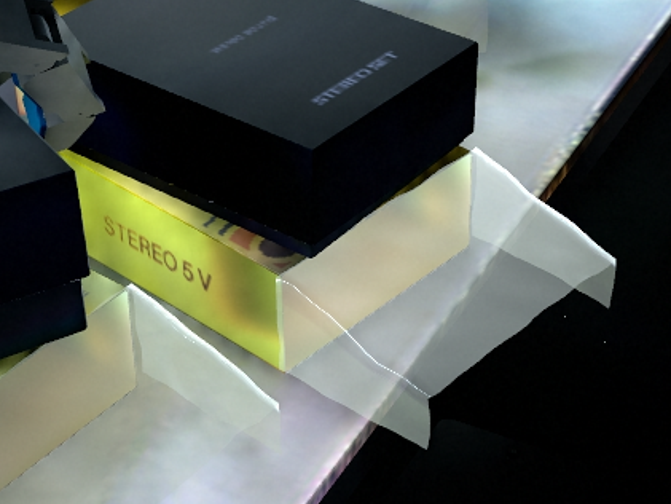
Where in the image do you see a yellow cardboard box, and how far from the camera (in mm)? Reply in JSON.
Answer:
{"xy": [402, 322], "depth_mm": 818}

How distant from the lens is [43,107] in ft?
2.44

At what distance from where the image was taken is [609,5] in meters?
1.13

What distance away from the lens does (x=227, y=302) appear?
865 mm

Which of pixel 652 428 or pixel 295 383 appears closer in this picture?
pixel 295 383

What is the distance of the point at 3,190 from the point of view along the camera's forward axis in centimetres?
73.2

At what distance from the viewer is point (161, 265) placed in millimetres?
889

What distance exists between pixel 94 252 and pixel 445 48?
0.651 feet

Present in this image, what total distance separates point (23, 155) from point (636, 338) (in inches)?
52.90

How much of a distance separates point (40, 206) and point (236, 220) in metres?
0.13

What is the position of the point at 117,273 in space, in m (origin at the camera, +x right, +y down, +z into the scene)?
(-0.105, 0.010, 0.923)

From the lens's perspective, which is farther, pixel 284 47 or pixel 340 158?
pixel 284 47

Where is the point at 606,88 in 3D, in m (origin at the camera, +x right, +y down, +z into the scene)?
(0.148, -0.090, 1.052)

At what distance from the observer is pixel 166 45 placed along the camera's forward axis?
87.2 cm

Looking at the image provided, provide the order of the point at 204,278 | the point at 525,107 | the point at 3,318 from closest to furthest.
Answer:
the point at 3,318 → the point at 204,278 → the point at 525,107

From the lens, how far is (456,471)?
1311 millimetres

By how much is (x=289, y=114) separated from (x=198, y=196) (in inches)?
2.65

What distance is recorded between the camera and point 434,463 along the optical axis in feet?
4.32
